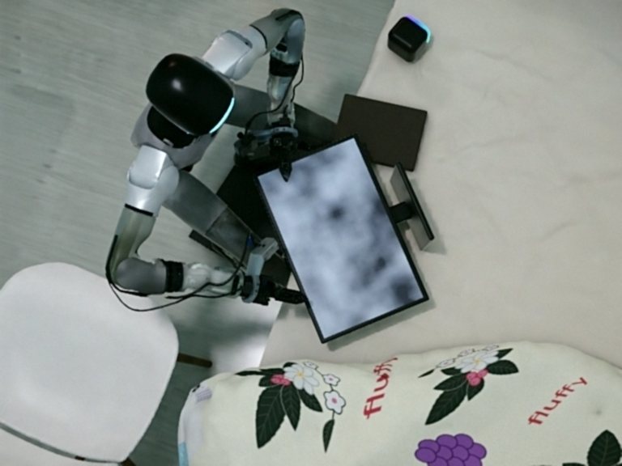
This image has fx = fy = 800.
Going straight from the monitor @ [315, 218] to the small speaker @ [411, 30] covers 1.6 feet.
